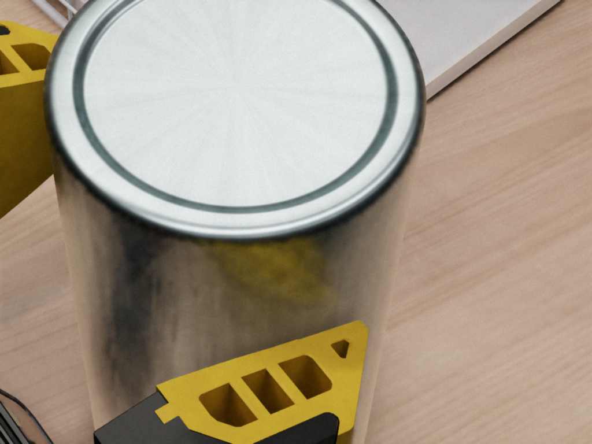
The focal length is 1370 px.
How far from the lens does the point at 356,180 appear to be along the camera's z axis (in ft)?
0.957

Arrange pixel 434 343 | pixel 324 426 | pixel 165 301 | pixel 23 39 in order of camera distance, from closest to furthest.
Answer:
pixel 324 426 < pixel 165 301 < pixel 23 39 < pixel 434 343

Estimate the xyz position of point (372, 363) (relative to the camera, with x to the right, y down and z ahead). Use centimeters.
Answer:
(2.1, 3.8, 37.0)

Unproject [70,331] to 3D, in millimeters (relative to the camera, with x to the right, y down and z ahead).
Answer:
(-74, 36, 450)

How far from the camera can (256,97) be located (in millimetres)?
306

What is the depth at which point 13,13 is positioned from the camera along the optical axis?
1.744ft

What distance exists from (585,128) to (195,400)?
276 millimetres

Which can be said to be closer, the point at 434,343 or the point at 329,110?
the point at 329,110

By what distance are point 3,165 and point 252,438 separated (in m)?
0.117

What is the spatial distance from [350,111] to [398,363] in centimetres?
16.2

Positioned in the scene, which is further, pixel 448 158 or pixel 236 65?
pixel 448 158

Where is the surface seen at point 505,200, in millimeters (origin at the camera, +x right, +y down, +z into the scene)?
(75, -8, 490)

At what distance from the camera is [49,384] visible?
43.9cm

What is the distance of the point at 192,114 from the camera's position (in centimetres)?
30.2

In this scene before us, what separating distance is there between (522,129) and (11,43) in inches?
8.88

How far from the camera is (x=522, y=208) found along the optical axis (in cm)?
48.8

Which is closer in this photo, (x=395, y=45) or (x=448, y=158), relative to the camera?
(x=395, y=45)

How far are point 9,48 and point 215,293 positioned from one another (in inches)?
3.69

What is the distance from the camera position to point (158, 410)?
0.273 meters

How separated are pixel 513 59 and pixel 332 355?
0.256 m

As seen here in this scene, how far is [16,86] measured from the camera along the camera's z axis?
0.335 meters

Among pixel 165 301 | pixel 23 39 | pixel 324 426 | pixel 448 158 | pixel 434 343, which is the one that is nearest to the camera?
pixel 324 426

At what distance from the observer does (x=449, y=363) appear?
450 mm
